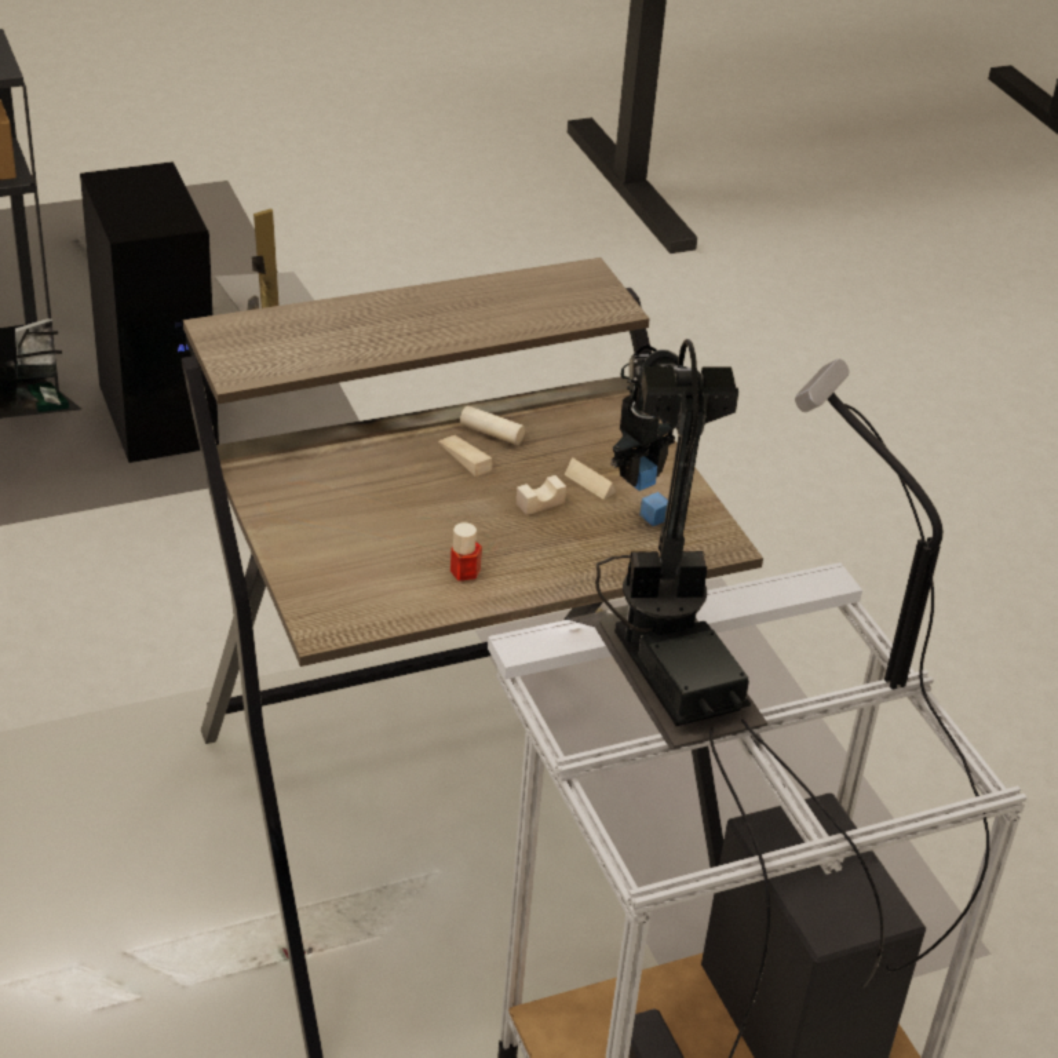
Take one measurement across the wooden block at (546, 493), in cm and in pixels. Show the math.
Real size ≈ 7.2 cm
Edges: (515, 503), (566, 487)
Apparent size = sqrt((566 - 515)^2 + (503 - 487)^2) = 53 px
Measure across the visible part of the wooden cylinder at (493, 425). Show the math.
Real size ≈ 9.4 cm
Edges: (461, 414), (523, 436)
Apparent size = sqrt((523 - 461)^2 + (436 - 414)^2) = 66 px
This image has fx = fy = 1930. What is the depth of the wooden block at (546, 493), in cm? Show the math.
Depth = focal length * real size / apparent size = 1930 * 7.2 / 53 = 262.2 cm
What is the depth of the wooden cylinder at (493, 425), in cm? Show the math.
Depth = focal length * real size / apparent size = 1930 * 9.4 / 66 = 274.9 cm
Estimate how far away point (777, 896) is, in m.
2.42
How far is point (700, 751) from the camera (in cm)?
289.5
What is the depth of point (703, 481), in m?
2.68
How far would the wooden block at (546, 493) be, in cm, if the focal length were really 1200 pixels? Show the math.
Depth = focal length * real size / apparent size = 1200 * 7.2 / 53 = 163.0 cm
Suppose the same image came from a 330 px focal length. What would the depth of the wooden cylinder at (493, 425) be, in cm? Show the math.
Depth = focal length * real size / apparent size = 330 * 9.4 / 66 = 47.0 cm
